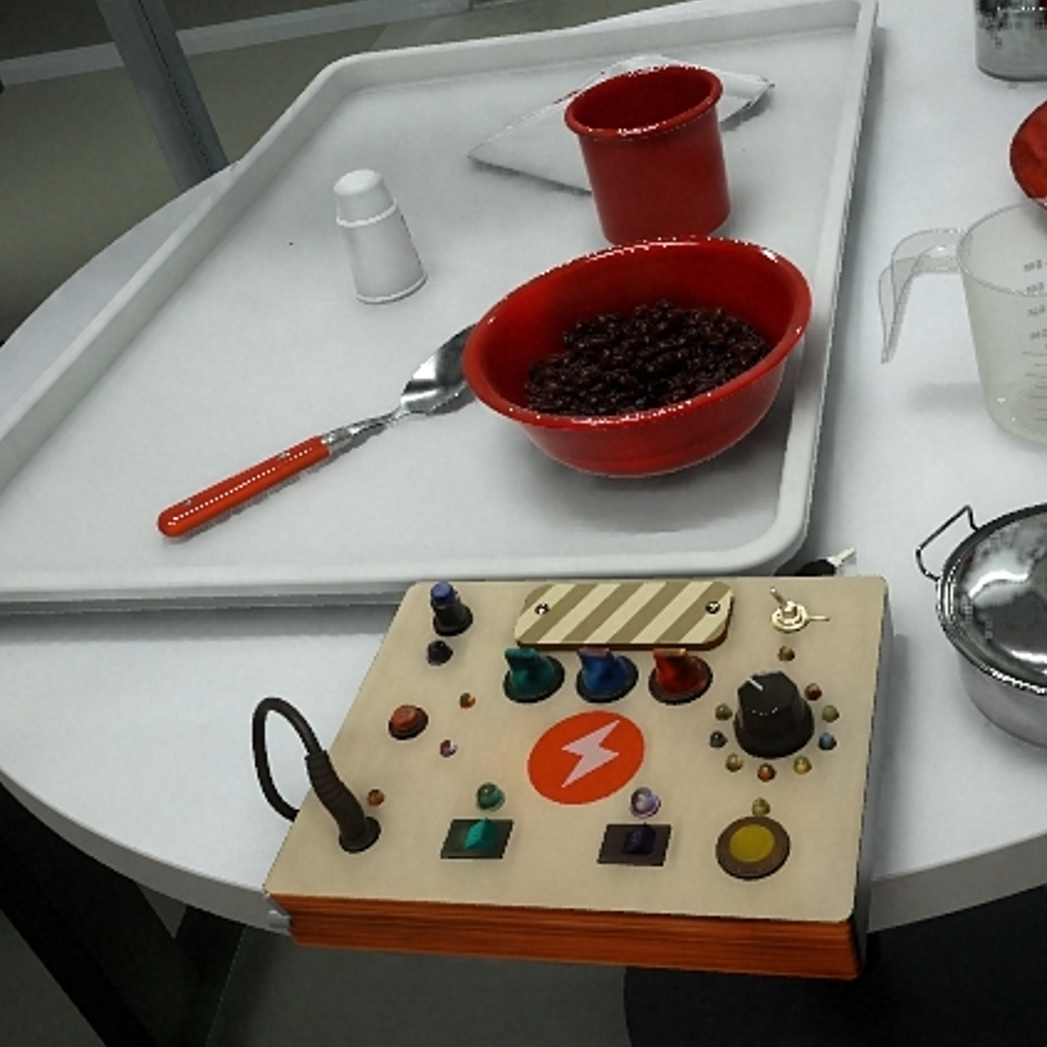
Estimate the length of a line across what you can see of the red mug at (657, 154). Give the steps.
Physical size ≈ 8.0 cm
Endpoints: (584, 162), (722, 147)
Size in pixels = √((722 − 584)² + (162 − 147)²) = 139 px
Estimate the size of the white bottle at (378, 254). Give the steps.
Physical size ≈ 7.7 cm
Endpoints: (346, 176), (398, 301)
Size in pixels = √((398 − 346)² + (301 − 176)²) = 135 px
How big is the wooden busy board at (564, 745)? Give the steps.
Physical size ≈ 19.7 cm
Endpoints: (339, 732), (883, 765)
Size in pixels = √((883 − 339)² + (765 − 732)²) = 545 px
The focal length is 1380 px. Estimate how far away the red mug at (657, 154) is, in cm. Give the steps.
Distance = focal length × physical size / size in pixels = 1380 × 8.0 / 139 = 79.4 cm
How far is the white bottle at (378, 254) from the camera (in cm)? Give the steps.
Distance = focal length × physical size / size in pixels = 1380 × 7.7 / 135 = 78.7 cm
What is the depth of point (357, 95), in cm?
112.7
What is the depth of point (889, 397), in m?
0.655
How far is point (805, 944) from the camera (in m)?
0.408
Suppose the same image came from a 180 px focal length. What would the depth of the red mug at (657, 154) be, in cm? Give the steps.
Distance = focal length × physical size / size in pixels = 180 × 8.0 / 139 = 10.4 cm
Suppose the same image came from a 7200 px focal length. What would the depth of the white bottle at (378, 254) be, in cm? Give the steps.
Distance = focal length × physical size / size in pixels = 7200 × 7.7 / 135 = 410.7 cm
